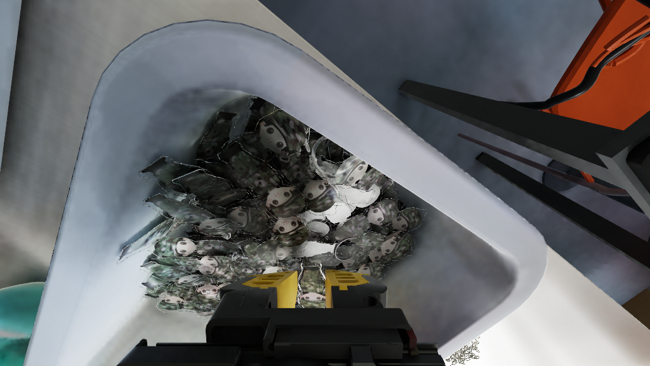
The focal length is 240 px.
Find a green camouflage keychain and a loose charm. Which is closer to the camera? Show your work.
Green camouflage keychain: at (308, 284), depth ≈ 17.0 cm
Loose charm: at (259, 182), depth ≈ 13.3 cm
Depths: 13.3 < 17.0
Closer to the camera: loose charm
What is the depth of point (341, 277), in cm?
13.5
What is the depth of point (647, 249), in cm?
49.6
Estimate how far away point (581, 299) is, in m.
0.290
